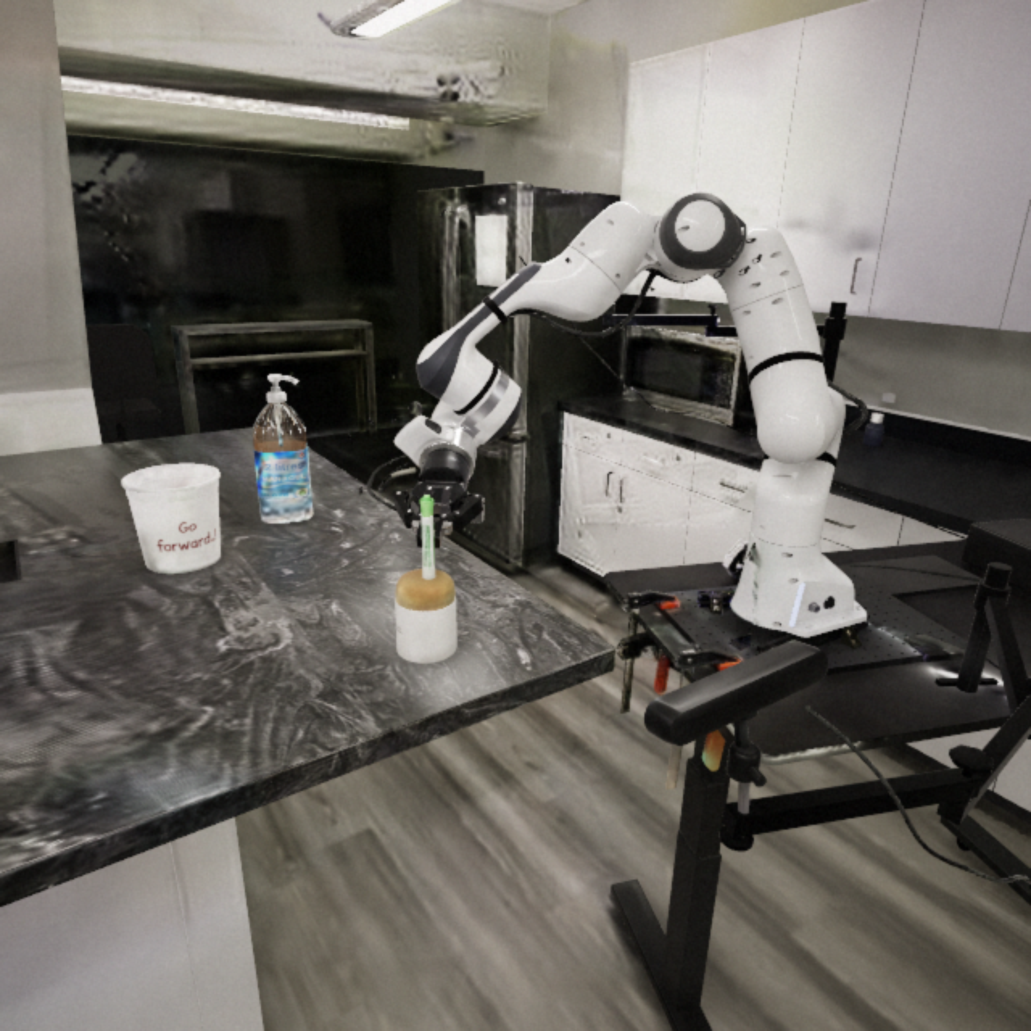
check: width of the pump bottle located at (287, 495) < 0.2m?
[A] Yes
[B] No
A
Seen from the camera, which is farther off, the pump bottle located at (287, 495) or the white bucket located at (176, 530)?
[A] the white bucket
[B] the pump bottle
B
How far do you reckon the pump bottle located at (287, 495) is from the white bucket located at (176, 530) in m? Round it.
0.3m
